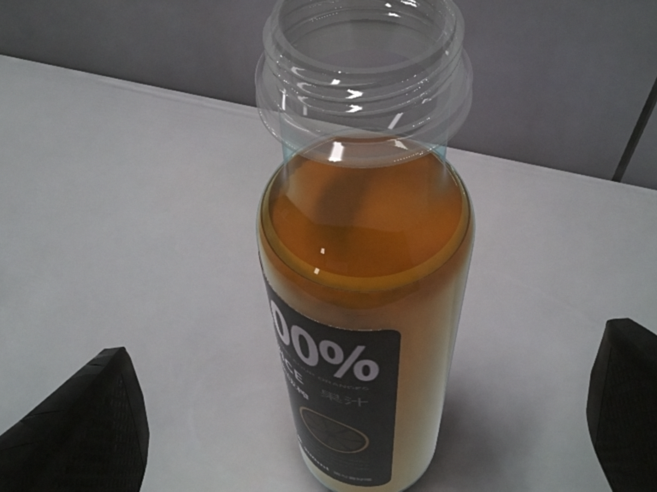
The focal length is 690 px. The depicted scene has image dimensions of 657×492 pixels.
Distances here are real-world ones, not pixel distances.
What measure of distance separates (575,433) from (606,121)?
14.4cm

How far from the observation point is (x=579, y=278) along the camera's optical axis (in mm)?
305

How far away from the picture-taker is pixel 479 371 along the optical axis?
0.280m

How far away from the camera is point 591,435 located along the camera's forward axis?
0.391ft

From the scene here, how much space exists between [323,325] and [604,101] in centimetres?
21.2

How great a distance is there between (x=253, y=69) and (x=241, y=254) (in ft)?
0.351

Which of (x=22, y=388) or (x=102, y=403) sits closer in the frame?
(x=102, y=403)

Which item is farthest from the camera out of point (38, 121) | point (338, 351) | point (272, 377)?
point (38, 121)

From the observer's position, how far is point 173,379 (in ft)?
0.935

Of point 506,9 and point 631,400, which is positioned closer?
point 631,400

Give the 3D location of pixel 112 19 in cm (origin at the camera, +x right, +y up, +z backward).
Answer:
(-11.6, 12.2, -37.4)

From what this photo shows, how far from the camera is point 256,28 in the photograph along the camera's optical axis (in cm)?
34.4

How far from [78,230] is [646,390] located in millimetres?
293

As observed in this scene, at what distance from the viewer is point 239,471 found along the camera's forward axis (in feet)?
0.853

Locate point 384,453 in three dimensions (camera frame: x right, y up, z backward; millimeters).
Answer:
(18, -65, -214)

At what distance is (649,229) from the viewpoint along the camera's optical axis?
0.320 meters

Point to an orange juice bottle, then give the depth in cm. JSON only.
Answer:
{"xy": [364, 371], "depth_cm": 17.0}

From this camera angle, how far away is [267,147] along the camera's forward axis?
0.366 metres
